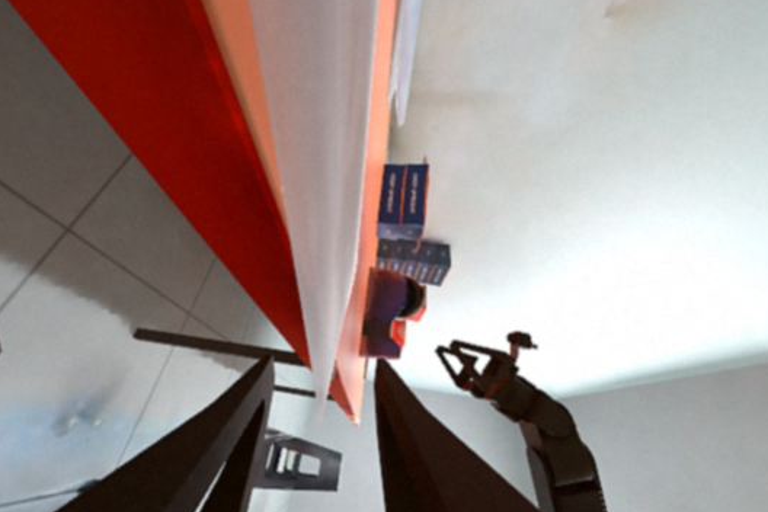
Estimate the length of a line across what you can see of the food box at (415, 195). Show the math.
Physical size ≈ 19.7 cm
Edges: (410, 239), (419, 164)
Size in pixels = √((419 − 410)² + (239 − 164)²) = 76 px
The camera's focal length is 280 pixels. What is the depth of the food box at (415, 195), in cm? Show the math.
Depth = focal length × physical size ÷ size in pixels = 280 × 19.7 ÷ 76 = 72.6 cm
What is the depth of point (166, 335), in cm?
95.4
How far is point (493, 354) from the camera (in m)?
0.426
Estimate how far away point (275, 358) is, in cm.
89.6
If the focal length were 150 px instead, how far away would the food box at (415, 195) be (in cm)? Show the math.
Depth = focal length × physical size ÷ size in pixels = 150 × 19.7 ÷ 76 = 38.9 cm
